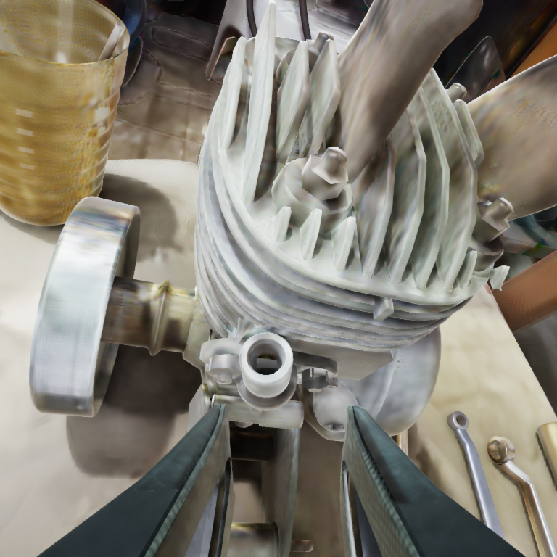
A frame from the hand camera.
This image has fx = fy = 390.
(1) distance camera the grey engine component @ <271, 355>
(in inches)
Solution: 5.5
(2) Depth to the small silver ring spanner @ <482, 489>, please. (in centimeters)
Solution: 32.6
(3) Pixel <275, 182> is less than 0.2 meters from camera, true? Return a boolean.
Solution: true
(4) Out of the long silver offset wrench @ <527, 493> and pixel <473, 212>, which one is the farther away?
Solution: long silver offset wrench @ <527, 493>
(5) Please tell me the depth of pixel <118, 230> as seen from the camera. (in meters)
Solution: 0.206
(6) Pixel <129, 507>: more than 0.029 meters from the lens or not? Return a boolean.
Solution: true
